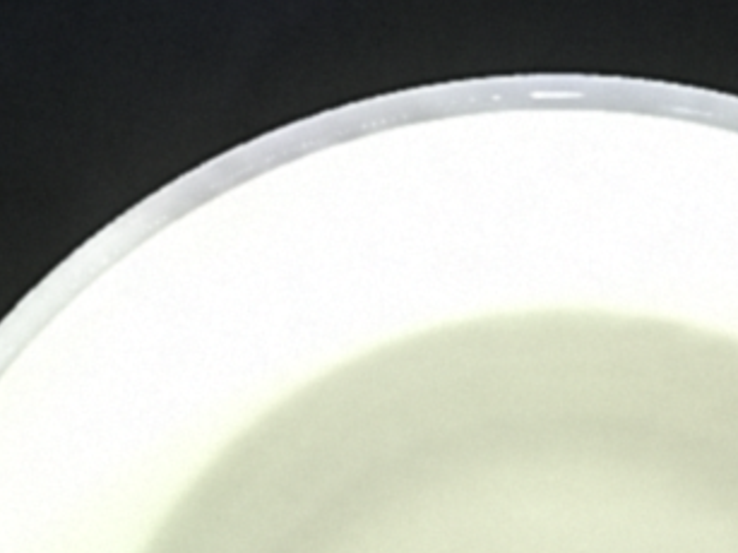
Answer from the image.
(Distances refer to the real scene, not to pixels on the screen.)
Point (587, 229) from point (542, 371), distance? 4.4 cm
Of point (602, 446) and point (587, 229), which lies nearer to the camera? Point (587, 229)
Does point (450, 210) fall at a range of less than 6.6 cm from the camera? No
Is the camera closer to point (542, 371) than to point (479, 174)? No
